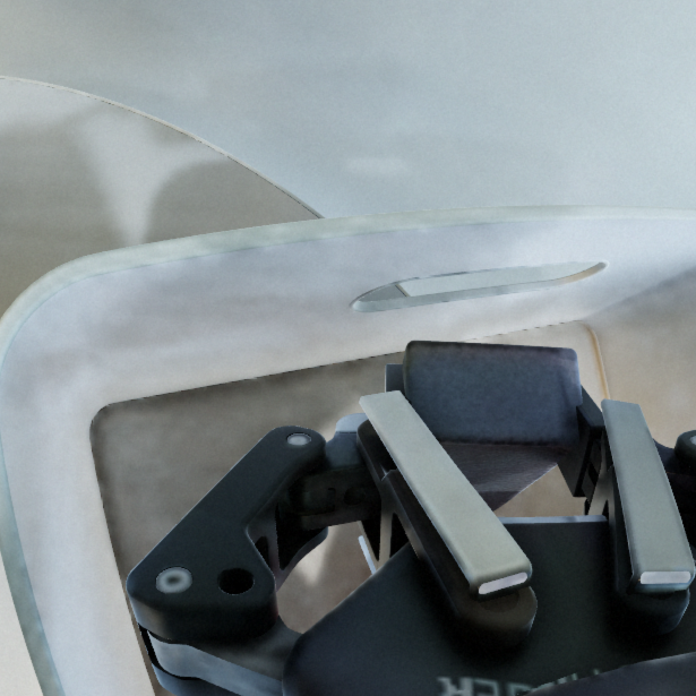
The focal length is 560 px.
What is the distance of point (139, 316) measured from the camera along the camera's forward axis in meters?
0.127

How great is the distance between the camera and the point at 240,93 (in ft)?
1.925

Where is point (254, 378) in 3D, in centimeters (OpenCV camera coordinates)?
(-4.4, 1.4, 25.8)

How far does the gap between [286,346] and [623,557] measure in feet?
0.490

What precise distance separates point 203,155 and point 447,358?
197 mm

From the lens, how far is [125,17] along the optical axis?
52.1 cm

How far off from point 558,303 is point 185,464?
7.43 inches

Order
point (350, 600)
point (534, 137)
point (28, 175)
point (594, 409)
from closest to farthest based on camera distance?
point (350, 600) → point (594, 409) → point (28, 175) → point (534, 137)

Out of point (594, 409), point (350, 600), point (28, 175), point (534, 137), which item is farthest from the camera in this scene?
point (534, 137)

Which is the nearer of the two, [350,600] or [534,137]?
[350,600]

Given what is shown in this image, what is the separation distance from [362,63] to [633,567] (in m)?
0.500

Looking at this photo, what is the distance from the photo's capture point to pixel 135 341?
0.482ft

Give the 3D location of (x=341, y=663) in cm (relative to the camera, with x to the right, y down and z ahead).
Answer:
(-0.1, 4.2, 6.6)

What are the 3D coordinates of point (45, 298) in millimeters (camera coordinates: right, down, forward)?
(-56, -9, 92)

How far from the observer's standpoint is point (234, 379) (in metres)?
0.250

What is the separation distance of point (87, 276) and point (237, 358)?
11.0 centimetres

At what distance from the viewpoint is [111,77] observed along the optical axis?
25.55 inches

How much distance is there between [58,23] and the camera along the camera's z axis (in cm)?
56.5

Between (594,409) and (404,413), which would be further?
(594,409)

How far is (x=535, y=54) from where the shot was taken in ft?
1.234

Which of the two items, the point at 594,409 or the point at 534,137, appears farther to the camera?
the point at 534,137

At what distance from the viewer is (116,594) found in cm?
19.6

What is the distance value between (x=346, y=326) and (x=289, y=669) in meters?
0.137
